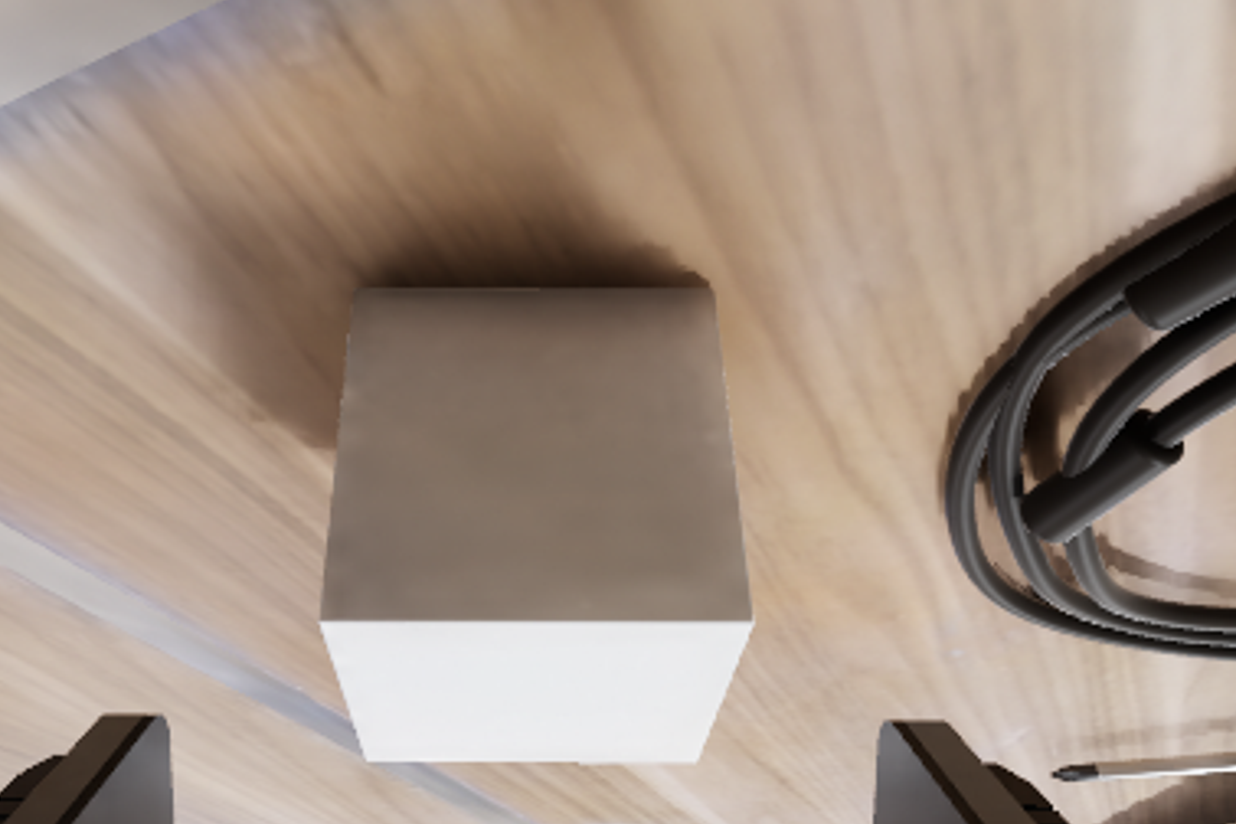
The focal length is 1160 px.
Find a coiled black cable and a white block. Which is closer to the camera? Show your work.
Coiled black cable: at (1123, 452), depth ≈ 21.7 cm
White block: at (590, 479), depth ≈ 18.4 cm
Comparison: 18.4 < 21.7
Closer: white block
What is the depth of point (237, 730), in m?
0.404
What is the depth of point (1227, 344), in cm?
22.0
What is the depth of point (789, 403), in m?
0.237
